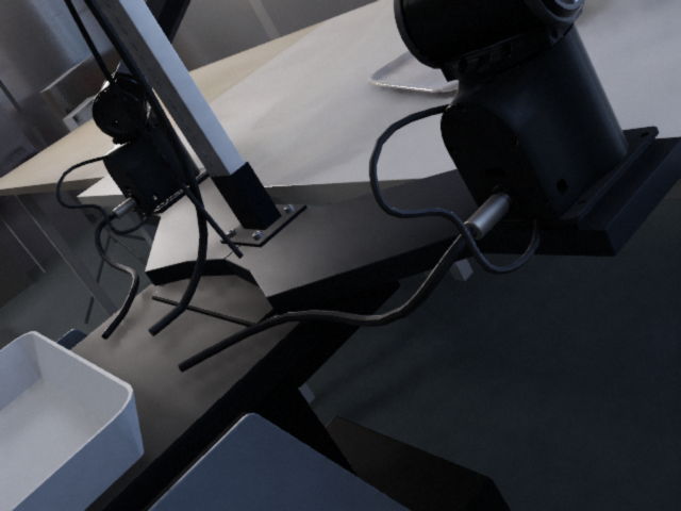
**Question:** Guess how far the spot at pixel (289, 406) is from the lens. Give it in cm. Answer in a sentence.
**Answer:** Seen from the camera, the spot at pixel (289, 406) lies at a depth of 62.0 centimetres.

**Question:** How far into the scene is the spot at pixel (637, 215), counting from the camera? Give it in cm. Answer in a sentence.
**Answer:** The depth at the spot at pixel (637, 215) is 42.6 centimetres.

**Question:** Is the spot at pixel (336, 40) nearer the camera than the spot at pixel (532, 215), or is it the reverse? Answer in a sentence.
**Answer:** Looking at the spot at pixel (336, 40) and the spot at pixel (532, 215), what sits nearer the lens is the spot at pixel (532, 215).

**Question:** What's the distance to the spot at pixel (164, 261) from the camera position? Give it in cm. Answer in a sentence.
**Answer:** The spot at pixel (164, 261) is at a depth of 75.2 centimetres.

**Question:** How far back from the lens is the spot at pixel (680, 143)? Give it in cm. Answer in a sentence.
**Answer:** Along the camera's viewing axis, the spot at pixel (680, 143) is 44.6 centimetres out.

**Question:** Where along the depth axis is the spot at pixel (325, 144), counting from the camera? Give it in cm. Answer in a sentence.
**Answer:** In this image, the depth of the spot at pixel (325, 144) is roughly 89.4 centimetres.

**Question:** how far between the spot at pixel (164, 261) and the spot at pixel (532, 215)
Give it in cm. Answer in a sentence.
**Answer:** The distance of the spot at pixel (164, 261) from the spot at pixel (532, 215) is about 42.9 centimetres.

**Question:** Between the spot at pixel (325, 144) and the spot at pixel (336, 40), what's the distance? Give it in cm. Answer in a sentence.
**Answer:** The spot at pixel (325, 144) and the spot at pixel (336, 40) sit about 67.5 centimetres from each other.

